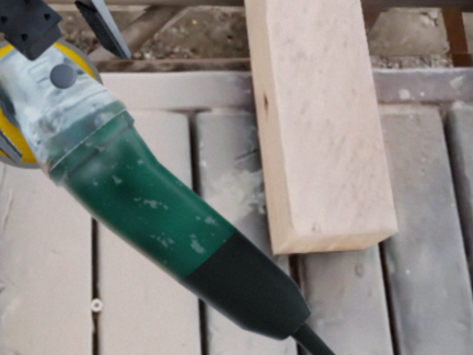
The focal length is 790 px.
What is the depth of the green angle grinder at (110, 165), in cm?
53.8
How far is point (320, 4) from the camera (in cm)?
59.4
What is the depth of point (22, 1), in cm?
41.9
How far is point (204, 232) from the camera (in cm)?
53.4
